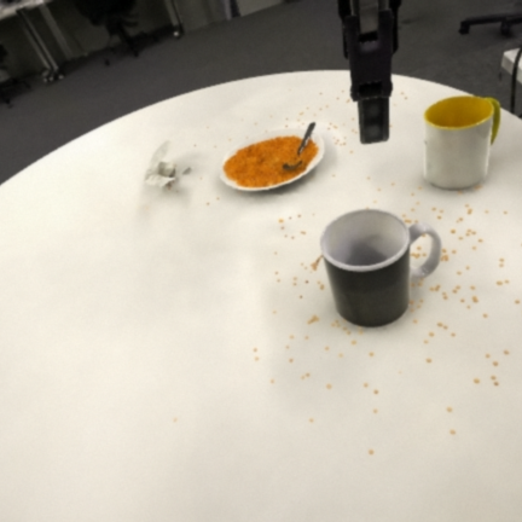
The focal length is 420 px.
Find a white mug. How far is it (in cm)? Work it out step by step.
Pixel: (456, 119)
Edge pixels: (462, 95), (462, 189)
Size in the image = 189 - 95 = 94 px
Physical size: about 12.5 cm
Distance from the camera = focal length * physical size / size in the image = 420 * 12.5 / 94 = 55.9 cm
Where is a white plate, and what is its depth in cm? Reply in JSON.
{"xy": [271, 134], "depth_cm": 80.2}
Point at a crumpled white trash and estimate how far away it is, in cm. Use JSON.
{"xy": [158, 169], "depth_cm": 80.0}
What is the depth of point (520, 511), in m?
0.32
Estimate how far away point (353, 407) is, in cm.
41.0
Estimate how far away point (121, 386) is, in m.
0.50
